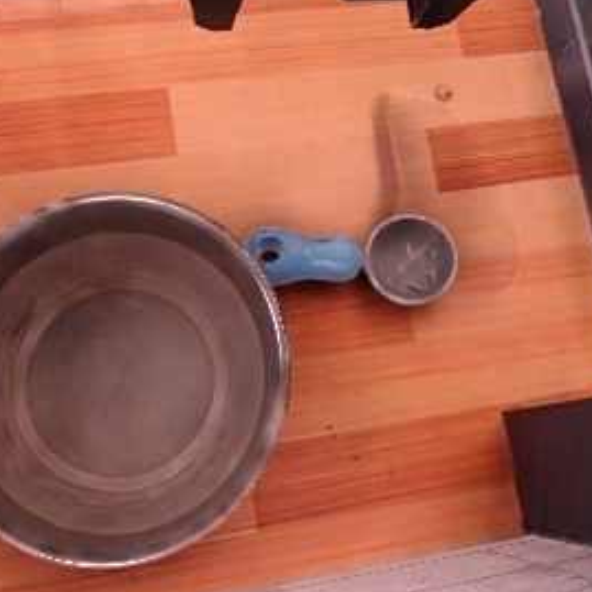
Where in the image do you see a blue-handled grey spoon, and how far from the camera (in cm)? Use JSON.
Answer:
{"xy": [401, 267], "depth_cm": 35.1}

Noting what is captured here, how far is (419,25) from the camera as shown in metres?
0.242

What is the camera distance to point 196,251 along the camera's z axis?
0.321 meters

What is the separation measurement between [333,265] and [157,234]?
6.8 cm

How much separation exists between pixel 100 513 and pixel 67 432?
32 mm

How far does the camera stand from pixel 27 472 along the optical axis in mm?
315

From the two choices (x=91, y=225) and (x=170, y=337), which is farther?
(x=170, y=337)

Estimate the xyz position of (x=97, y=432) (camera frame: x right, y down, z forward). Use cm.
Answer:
(-7.4, 5.0, 32.5)

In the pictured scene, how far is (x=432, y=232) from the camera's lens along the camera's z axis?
1.126ft

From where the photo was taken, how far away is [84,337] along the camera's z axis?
0.331m

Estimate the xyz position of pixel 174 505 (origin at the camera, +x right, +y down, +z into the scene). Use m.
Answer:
(-0.043, 0.074, 0.314)

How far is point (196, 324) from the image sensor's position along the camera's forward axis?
337mm

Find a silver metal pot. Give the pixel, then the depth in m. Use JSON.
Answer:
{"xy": [58, 348], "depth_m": 0.328}

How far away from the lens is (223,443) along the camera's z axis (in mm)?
327

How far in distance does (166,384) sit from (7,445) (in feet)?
0.198

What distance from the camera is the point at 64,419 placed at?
1.064 ft

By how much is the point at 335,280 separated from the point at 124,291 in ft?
0.271
